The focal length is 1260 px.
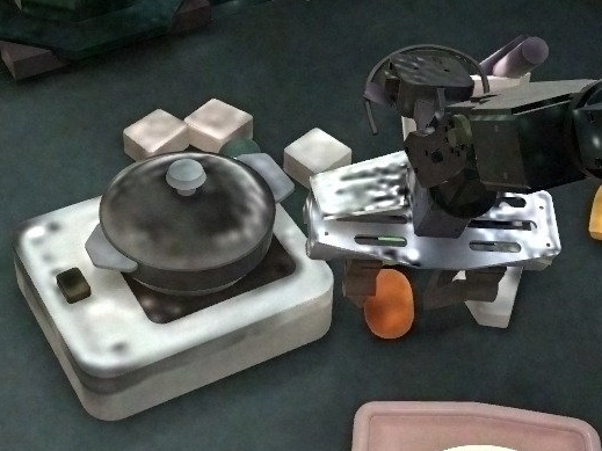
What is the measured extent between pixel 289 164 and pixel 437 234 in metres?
0.24

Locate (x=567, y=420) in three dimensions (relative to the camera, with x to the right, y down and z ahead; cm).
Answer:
(16.3, 12.0, 80.4)

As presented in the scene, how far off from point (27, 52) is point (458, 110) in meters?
0.49

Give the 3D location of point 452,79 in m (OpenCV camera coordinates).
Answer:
(0.093, -0.090, 0.783)

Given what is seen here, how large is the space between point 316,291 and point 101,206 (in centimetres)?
15.2

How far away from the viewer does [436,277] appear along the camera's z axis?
33.38 inches

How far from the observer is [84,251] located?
33.43 inches

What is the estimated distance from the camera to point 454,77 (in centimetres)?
78.7

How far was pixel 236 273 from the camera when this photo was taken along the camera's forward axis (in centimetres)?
80.8

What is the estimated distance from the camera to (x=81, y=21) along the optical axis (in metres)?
1.06

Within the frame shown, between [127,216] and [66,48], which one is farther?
[66,48]

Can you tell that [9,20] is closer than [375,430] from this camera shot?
No

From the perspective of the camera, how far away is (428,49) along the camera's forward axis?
32.63 inches

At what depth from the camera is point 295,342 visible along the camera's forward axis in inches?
33.33

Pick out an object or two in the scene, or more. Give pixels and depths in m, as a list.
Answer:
- dark grey pot [162, 278]: 0.798 m
- dark cookware [229, 201]: 0.818 m

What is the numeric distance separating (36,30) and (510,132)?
0.59 meters

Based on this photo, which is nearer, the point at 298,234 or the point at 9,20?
the point at 298,234

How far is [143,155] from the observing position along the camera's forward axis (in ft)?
3.19
